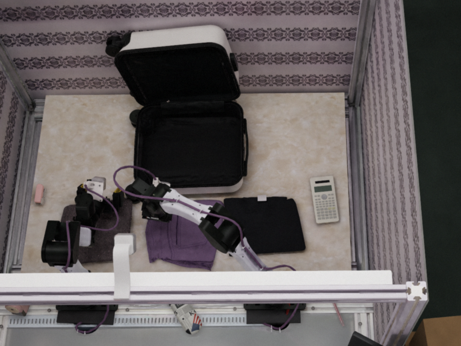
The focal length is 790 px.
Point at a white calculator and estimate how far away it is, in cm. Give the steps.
Location: (322, 201)
Edges: (312, 201), (336, 198)
Span in pixels = √((336 - 312)² + (201 - 198)²) = 24 px
Real span ≈ 8.0 cm
Distance from the camera = focal length · real span / span in pixels = 790 · 8.0 / 24 = 263.3 cm
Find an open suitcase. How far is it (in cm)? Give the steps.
Location: (176, 71)
Edges: (167, 29), (192, 193)
Span in pixels = √((192 - 167)² + (193 - 29)²) = 166 px
Real span ≈ 54.6 cm
Distance from the camera = focal length · real span / span in pixels = 790 · 54.6 / 166 = 259.8 cm
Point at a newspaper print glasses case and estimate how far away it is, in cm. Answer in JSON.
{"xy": [193, 320], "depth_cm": 249.5}
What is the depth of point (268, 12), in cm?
247.7
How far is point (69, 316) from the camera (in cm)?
254.1
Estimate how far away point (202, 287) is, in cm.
159.2
